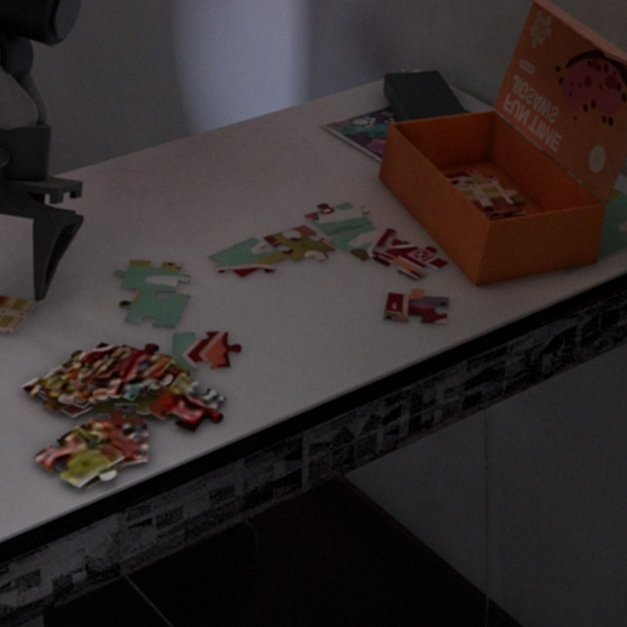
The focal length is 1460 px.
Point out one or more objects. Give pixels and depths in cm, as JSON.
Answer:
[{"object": "orange puzzle box", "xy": [484, 136], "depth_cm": 148.0}]

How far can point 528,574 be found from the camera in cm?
183.7

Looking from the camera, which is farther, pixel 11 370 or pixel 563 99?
pixel 563 99

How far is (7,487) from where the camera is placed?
3.443ft

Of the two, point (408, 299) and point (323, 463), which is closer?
point (323, 463)

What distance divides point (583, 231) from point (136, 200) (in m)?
0.43

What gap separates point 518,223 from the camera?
127.6 centimetres

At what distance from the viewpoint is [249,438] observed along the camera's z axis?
1111mm

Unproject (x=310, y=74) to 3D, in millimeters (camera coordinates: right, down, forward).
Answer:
(-4, -307, 1880)

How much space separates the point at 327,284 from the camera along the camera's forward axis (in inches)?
50.97

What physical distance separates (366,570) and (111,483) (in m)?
1.07

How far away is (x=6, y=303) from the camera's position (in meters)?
1.25

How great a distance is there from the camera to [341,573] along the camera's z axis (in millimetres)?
2070

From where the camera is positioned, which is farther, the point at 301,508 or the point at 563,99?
the point at 301,508

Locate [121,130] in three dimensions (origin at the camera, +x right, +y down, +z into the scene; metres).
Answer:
(-0.308, -0.294, 2.355)

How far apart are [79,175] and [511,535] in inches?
29.29

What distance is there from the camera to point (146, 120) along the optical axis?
89.58 inches

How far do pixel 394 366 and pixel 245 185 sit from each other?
1.095ft
